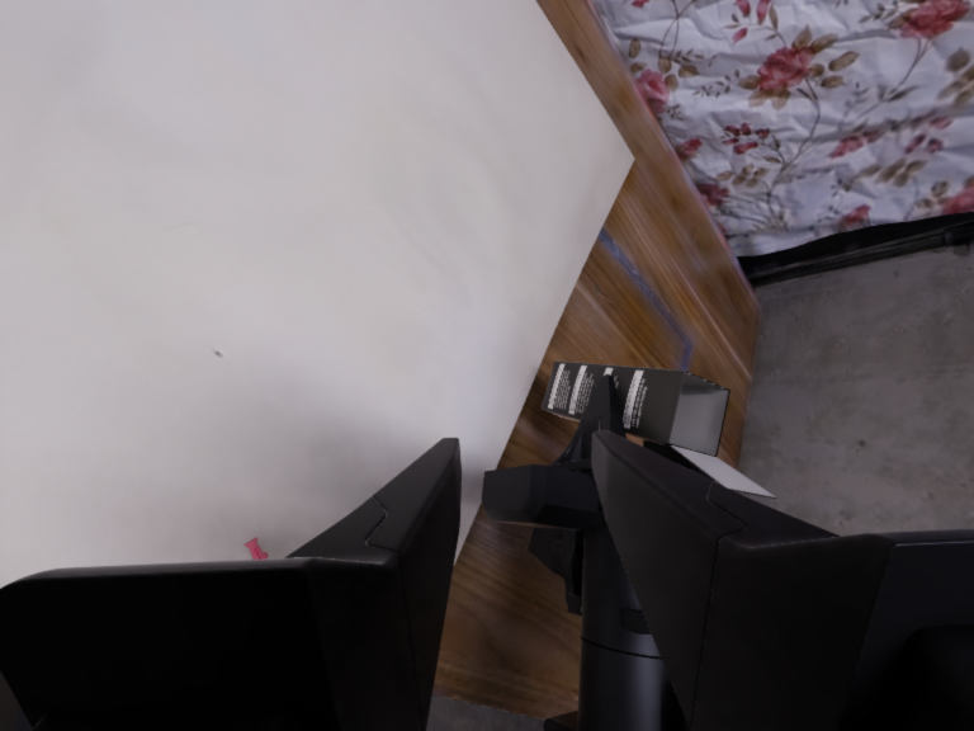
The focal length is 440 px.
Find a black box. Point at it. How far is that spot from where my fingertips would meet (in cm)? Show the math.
Where the fingertips would meet: pixel (526, 454), depth ≈ 11.2 cm
Black box: pixel (693, 421), depth ≈ 28.1 cm
Ahead = object depth - fingertip depth = 28.1 - 11.2 = 16.9 cm
Right of the fingertips ≈ 12.1 cm
Down from the fingertips ≈ 1.3 cm
Straight-line distance = sqrt(ahead^2 + right^2 + down^2) = sqrt(16.9^2 + 12.1^2 + 1.3^2) = 20.8 cm
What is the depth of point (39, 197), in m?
0.201
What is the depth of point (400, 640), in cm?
6.0
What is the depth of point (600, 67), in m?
0.552
